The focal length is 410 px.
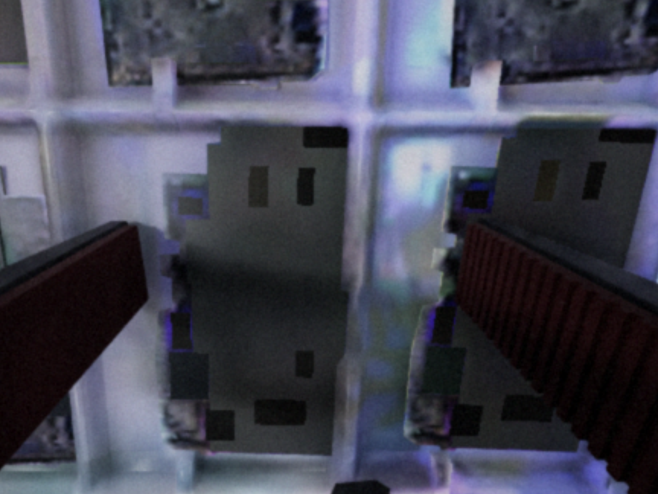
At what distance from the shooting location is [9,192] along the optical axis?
10.5cm

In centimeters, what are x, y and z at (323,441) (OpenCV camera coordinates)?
(-0.2, 6.0, 11.9)

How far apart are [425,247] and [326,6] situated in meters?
0.065

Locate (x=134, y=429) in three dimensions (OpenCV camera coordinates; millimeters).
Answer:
(-61, 56, 113)

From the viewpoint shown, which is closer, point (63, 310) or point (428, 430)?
point (63, 310)

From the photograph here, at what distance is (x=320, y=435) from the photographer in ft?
0.389

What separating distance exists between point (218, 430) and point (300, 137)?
0.086 metres

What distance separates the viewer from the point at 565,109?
4.65 inches

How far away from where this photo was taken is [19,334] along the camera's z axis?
2.19 inches

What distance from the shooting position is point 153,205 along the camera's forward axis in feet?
0.363

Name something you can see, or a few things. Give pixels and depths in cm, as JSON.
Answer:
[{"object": "dark board", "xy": [279, 281], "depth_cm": 11.3}]

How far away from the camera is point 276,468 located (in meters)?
0.120

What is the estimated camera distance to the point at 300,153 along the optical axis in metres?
0.112

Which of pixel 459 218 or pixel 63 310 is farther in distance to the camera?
pixel 459 218

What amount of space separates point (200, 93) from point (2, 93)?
0.051 meters

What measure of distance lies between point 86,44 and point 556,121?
0.389ft

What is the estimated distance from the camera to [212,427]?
114mm
